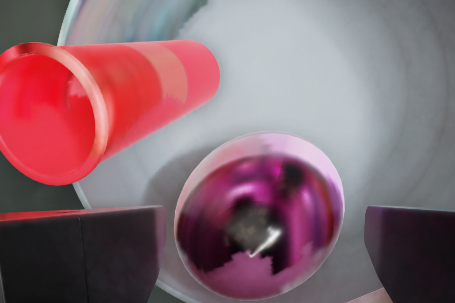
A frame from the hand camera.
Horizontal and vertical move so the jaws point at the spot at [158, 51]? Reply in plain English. Just 2.8 centimeters to the left and 4.4 centimeters up.
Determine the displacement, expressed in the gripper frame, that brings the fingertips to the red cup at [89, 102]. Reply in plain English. 4.7 centimeters to the left, 3.0 centimeters up and 0.8 centimeters forward in the gripper frame.
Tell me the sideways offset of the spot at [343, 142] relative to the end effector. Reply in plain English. Just about 3.0 centimeters to the right.
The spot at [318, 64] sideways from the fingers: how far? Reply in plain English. My estimate is 2.1 centimeters to the right.
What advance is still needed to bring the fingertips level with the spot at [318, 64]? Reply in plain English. 4.9 centimeters in the pointing direction.
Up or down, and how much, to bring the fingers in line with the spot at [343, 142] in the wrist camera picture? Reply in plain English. Nudge it 1.0 centimeters up.
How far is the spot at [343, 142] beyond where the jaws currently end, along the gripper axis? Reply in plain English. 4.6 centimeters along the approach axis.
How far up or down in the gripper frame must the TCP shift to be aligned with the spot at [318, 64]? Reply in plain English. Go 3.7 centimeters up.
